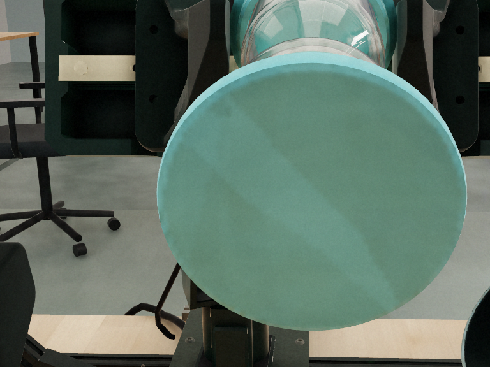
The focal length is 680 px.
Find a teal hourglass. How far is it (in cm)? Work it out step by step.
Location: (305, 149)
Edge pixels: (160, 165), (463, 165)
Apparent span = 463 - 160 = 303 px
Physical span ~ 4.3 cm
Depth = focal length * physical span / apparent span = 680 * 4.3 / 303 = 9.7 cm
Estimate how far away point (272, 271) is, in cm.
10.6
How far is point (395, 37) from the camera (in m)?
0.19
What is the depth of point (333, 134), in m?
0.10
